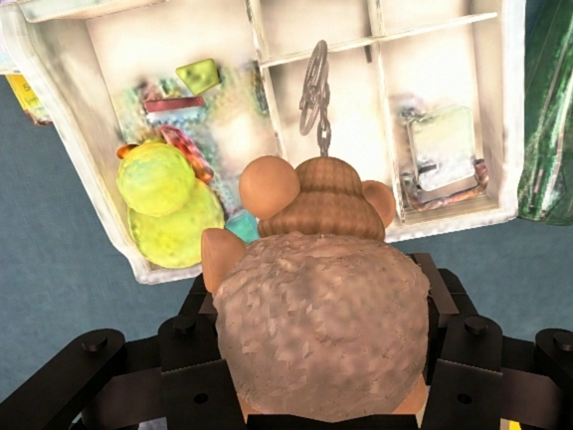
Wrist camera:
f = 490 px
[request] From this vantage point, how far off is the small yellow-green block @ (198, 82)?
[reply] Approx. 0.259 m
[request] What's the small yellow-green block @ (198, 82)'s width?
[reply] Approx. 0.018 m
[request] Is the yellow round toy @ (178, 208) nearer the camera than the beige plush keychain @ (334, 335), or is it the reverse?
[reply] The beige plush keychain
